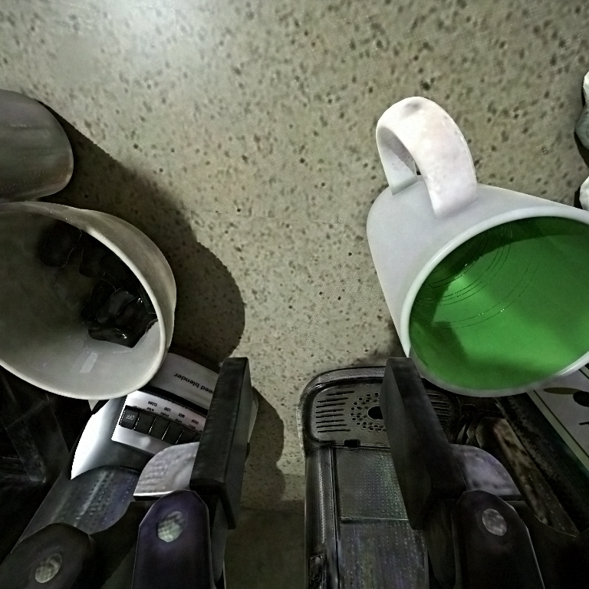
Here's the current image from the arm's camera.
In camera coordinates, the white mug seen at (494, 298) has a depth of 18.4 cm.
Compared with the surface at (215, 500), the surface at (534, 344) is farther from the lens by 8.6 cm.
Seen from the camera, the surface at (465, 238) lies at a depth of 10.8 cm.
The 3D distance between the white mug seen at (494, 298) and the surface at (534, 344) comes to 4.1 cm.
Measured point to point, the surface at (276, 169) and the surface at (215, 500) are 22.7 cm apart.
The estimated depth of the surface at (276, 169) from the camera is 24.4 cm.
The range from the camera to the surface at (577, 583) is 5.3 cm.
The scene depth at the surface at (333, 158) is 23.7 cm.
